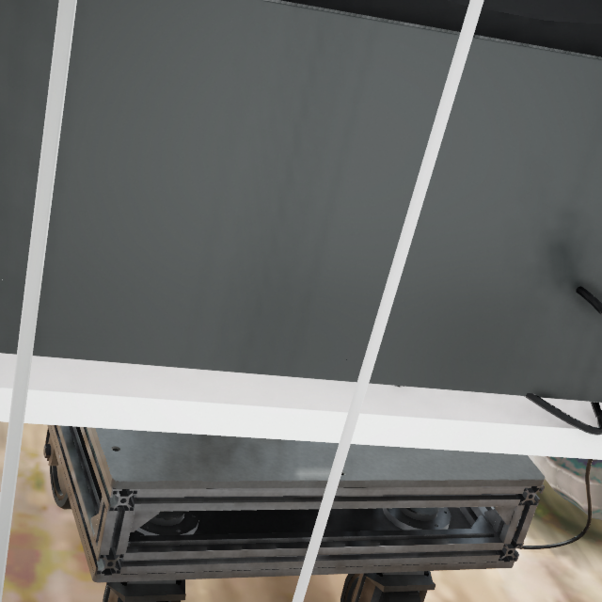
<question>Find the distance between the surface at (548, 55) and the surface at (77, 160). Use centimetres. Tell me briefly.</question>
<answer>They're about 29.5 centimetres apart.</answer>
<question>Relative to the camera, is the surface at (548, 55) nearer than the surface at (184, 507)? Yes or no?</question>
<answer>yes</answer>
<question>From the camera, how far is the surface at (77, 160)? Use centimetres. Tell me briefly.</question>
<answer>It's 75.8 centimetres away.</answer>
<question>Depth to the surface at (539, 55), please. Use centimetres. Tell me briefly.</question>
<answer>That's 79.5 centimetres.</answer>
<question>what is distance of the surface at (411, 87) to the camera
Use centimetres. Tell me briefly.</question>
<answer>Its depth is about 78.6 centimetres.</answer>
<question>Roughly how far is the surface at (411, 87) from the surface at (184, 507) in the actual scene? Use centimetres. Tell me briefly.</question>
<answer>About 72.5 centimetres apart.</answer>
<question>Give the 3D distance separating the surface at (562, 99) and the surface at (294, 158). Use centimetres. Tell me briefly.</question>
<answer>They're about 17.5 centimetres apart.</answer>
